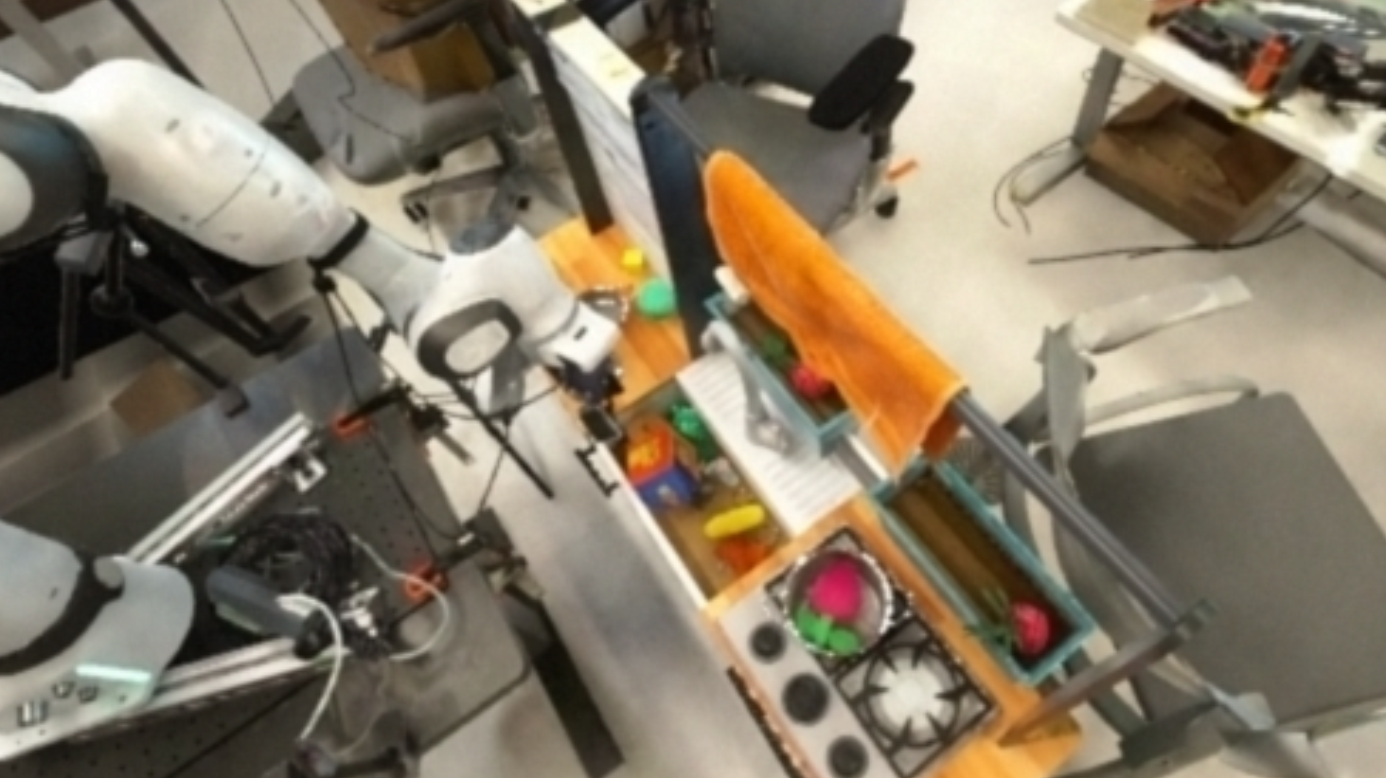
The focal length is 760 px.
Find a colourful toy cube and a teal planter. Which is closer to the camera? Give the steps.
Colourful toy cube: at (671, 458), depth ≈ 109.0 cm
Teal planter: at (984, 552), depth ≈ 87.9 cm
Comparison: 87.9 < 109.0
Answer: teal planter
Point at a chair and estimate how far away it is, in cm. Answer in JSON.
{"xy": [359, 154], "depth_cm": 162.6}
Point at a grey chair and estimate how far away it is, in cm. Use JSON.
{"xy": [1202, 478], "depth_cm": 116.3}
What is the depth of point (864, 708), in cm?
90.1
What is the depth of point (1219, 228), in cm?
188.1
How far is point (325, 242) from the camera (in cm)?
77.2
